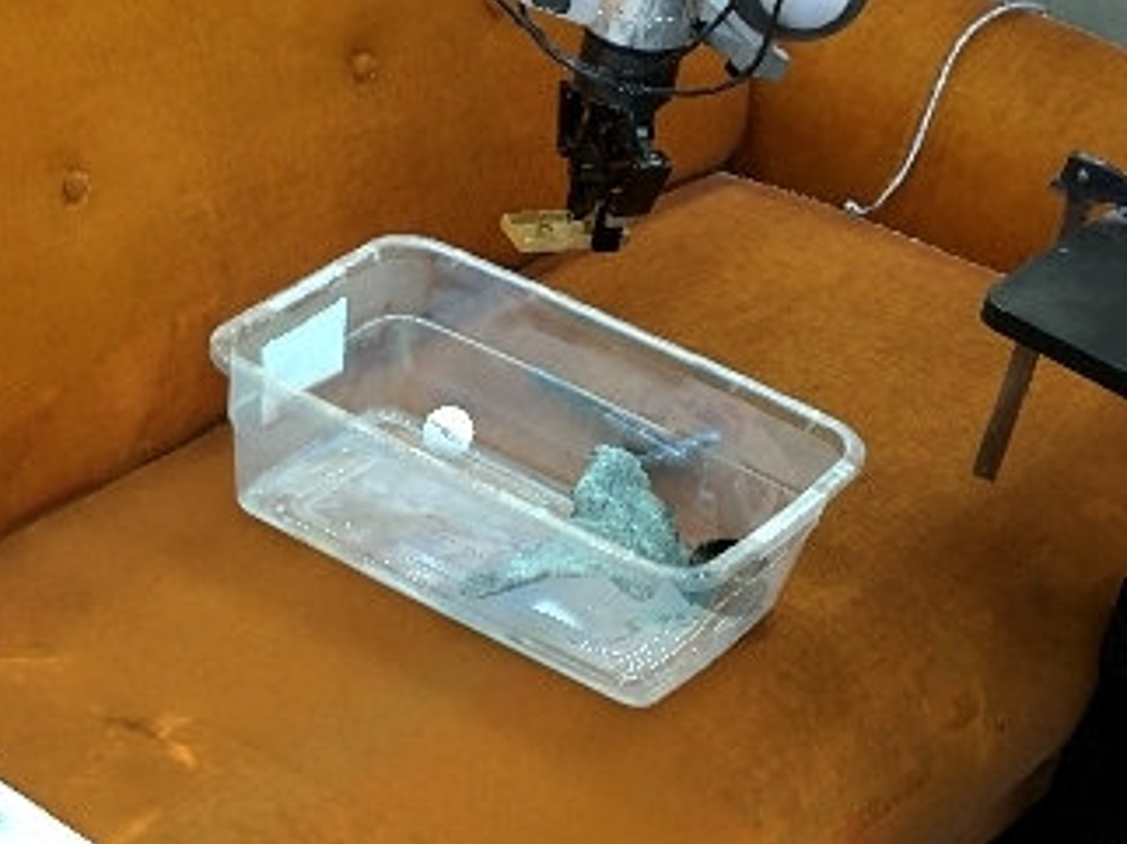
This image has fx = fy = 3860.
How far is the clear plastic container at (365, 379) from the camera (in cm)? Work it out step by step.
Real size ~ 41.7 cm
Edges: (236, 315), (782, 588)
Size in pixels = sqrt((782 - 236)**2 + (588 - 315)**2) = 610 px
Depth = focal length * real size / size in pixels = 3860 * 41.7 / 610 = 263.9 cm
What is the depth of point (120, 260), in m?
2.688
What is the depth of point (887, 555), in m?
2.803
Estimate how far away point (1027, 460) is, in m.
2.959
